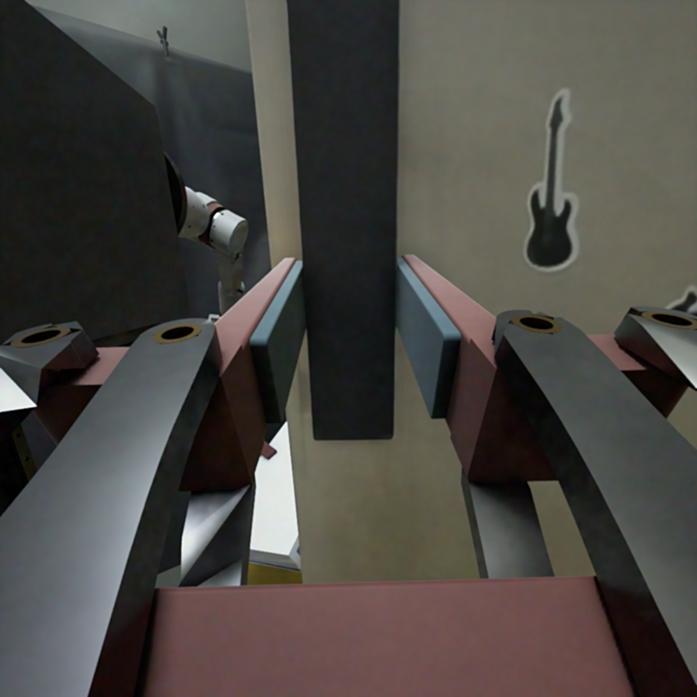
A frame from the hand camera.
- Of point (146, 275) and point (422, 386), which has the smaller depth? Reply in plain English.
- Closer: point (422, 386)
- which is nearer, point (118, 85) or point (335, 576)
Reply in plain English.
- Should be point (335, 576).
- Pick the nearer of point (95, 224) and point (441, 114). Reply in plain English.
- The nearer one is point (441, 114).
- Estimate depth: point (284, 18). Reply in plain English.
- Its depth is about 10.5 cm.
